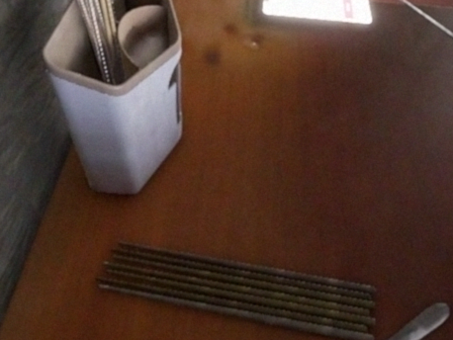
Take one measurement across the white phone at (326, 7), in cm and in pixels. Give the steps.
Actual size ~ 15.8 cm
Opposite edges: (261, 2), (371, 12)
Size in the image = sqrt((371 - 261)**2 + (12 - 2)**2) = 110 px
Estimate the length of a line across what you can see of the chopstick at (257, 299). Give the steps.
Actual size ~ 22.3 cm
Opposite edges: (105, 270), (374, 322)
Size in the image = sqrt((374 - 105)**2 + (322 - 270)**2) = 274 px
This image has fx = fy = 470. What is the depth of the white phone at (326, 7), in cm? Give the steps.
Depth = focal length * actual size / size in the image = 470 * 15.8 / 110 = 67.5 cm
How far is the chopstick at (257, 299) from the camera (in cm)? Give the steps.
Depth = focal length * actual size / size in the image = 470 * 22.3 / 274 = 38.3 cm
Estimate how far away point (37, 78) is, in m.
0.439
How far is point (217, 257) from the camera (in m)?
0.414
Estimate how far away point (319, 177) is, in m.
0.481
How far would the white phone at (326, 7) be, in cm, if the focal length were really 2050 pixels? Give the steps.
Depth = focal length * actual size / size in the image = 2050 * 15.8 / 110 = 294.5 cm
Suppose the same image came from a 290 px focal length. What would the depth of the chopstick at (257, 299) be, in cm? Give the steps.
Depth = focal length * actual size / size in the image = 290 * 22.3 / 274 = 23.6 cm
